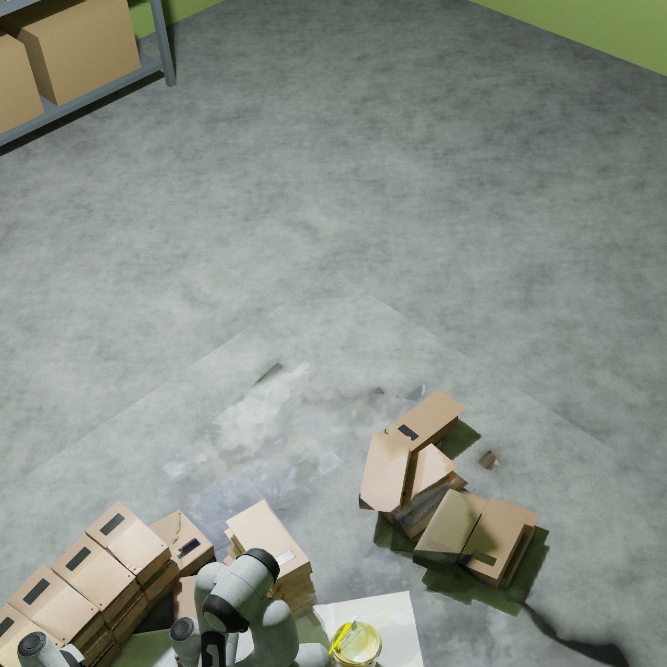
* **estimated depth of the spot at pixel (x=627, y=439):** 11.3 feet
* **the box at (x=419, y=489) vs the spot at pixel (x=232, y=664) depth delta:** 2.0 feet
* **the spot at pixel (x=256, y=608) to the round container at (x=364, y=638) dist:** 2.1 feet
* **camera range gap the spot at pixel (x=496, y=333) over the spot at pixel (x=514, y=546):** 2.7 feet
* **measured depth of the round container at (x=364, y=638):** 9.3 feet
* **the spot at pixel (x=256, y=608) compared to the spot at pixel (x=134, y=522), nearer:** The spot at pixel (x=256, y=608)
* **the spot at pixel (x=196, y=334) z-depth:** 13.0 feet
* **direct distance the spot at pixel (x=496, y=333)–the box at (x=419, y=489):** 3.0 feet
